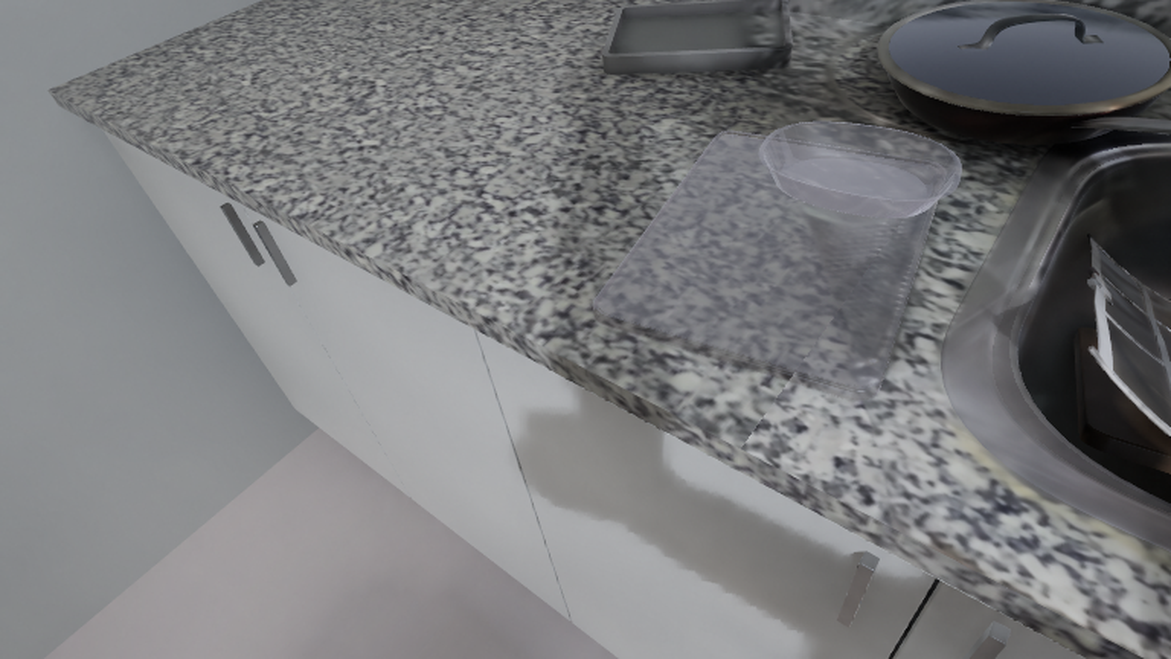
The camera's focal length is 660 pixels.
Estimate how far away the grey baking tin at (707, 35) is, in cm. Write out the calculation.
True size ≈ 21.8 cm
Edge pixels: (607, 39), (791, 33)
Apparent size = √((791 - 607)² + (39 - 33)²) = 184 px
Distance from the camera = focal length × true size / apparent size = 660 × 21.8 / 184 = 78.2 cm
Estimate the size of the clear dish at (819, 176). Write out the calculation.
True size ≈ 15.7 cm
Edge pixels: (759, 155), (958, 183)
Apparent size = √((958 - 759)² + (183 - 155)²) = 201 px
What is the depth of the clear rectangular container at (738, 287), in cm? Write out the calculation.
True size ≈ 20.9 cm
Edge pixels: (652, 220), (906, 299)
Apparent size = √((906 - 652)² + (299 - 220)²) = 266 px
Distance from the camera = focal length × true size / apparent size = 660 × 20.9 / 266 = 51.9 cm
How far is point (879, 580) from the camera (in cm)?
46.3
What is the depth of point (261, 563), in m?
1.40
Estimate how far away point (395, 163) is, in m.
0.71
